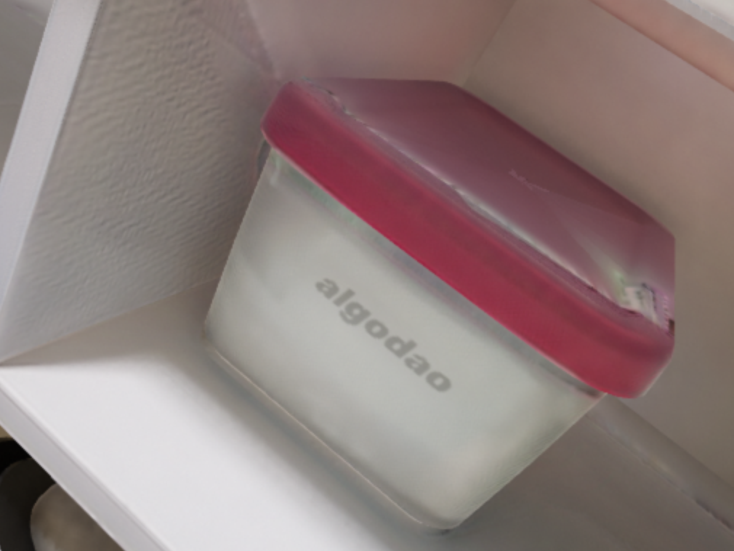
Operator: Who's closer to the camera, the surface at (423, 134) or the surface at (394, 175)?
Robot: The surface at (394, 175)
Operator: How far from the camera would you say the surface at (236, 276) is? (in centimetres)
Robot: About 20.1 cm
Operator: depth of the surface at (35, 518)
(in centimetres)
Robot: About 21.7 cm
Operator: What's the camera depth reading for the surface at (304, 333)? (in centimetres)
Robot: About 19.4 cm
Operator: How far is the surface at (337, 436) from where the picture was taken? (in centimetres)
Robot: About 20.1 cm
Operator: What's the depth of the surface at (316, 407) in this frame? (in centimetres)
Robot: About 20.1 cm
